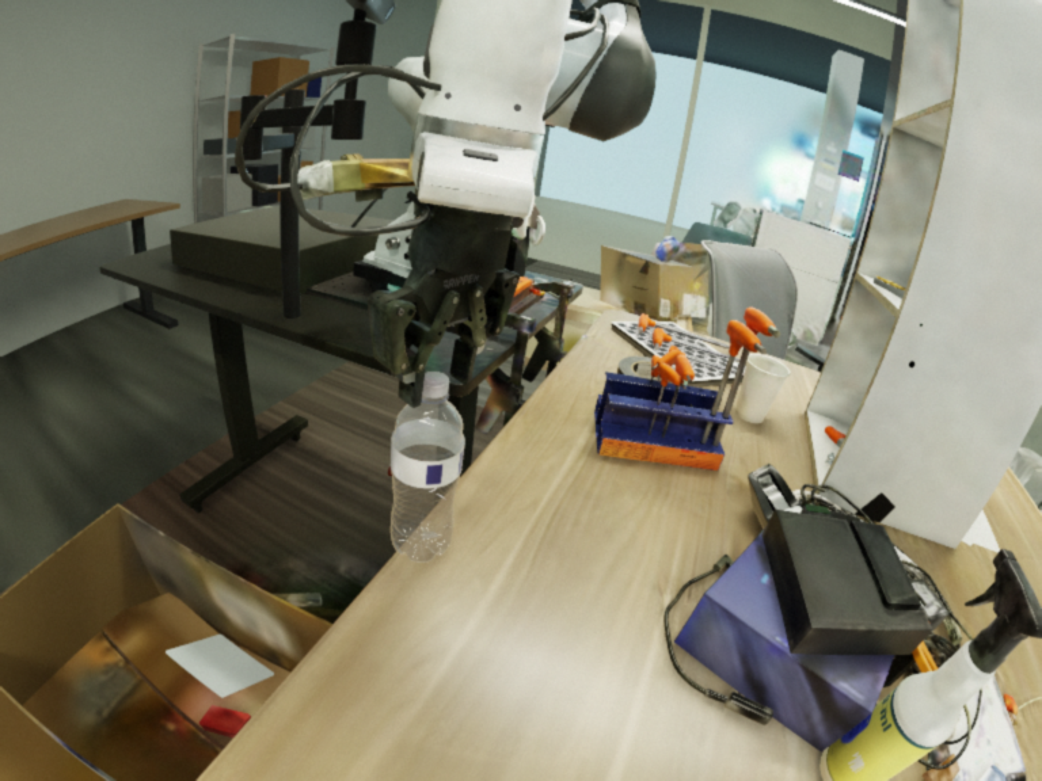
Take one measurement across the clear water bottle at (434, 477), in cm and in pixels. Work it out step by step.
Real size ~ 6.3 cm
Edge pixels: (392, 477), (459, 477)
Size in pixels = 459 - 392 = 67 px
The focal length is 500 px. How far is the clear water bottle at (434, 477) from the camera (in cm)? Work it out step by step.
Distance from the camera = focal length * real size / size in pixels = 500 * 6.3 / 67 = 47.0 cm
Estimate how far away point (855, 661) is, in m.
0.321
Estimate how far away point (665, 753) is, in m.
0.326
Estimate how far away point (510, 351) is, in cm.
77.9
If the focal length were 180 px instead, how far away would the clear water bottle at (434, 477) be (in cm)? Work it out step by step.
Distance from the camera = focal length * real size / size in pixels = 180 * 6.3 / 67 = 16.9 cm
